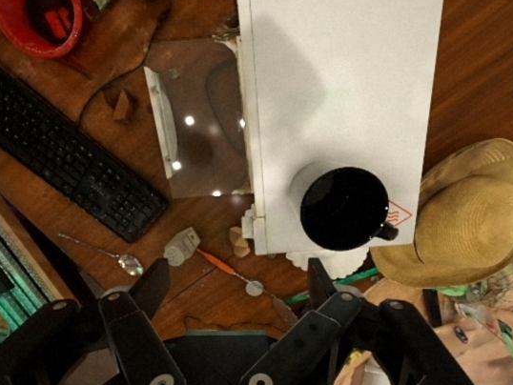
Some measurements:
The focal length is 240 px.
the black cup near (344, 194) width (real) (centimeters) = 8.5
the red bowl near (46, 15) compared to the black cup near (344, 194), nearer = black cup
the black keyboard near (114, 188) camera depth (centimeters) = 50.8
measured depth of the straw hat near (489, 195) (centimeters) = 39.3
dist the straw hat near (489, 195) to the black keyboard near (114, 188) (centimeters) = 68.3
